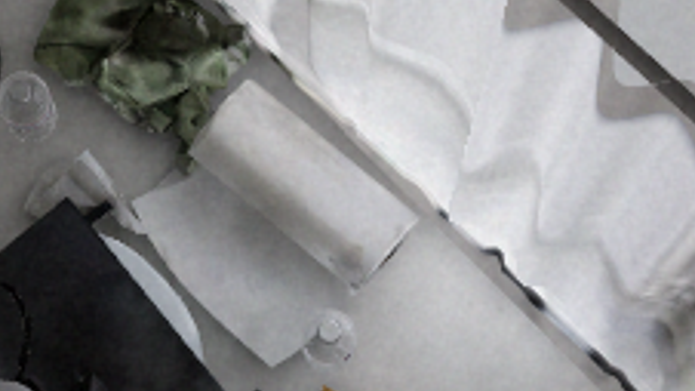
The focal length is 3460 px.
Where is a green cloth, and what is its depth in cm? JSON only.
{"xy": [146, 63], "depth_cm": 425.4}
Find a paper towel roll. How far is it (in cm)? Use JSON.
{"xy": [244, 229], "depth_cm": 428.1}
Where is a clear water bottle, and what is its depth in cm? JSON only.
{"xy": [32, 115], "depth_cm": 416.0}
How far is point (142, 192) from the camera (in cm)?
430.1
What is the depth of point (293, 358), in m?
4.26
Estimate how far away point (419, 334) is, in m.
4.25
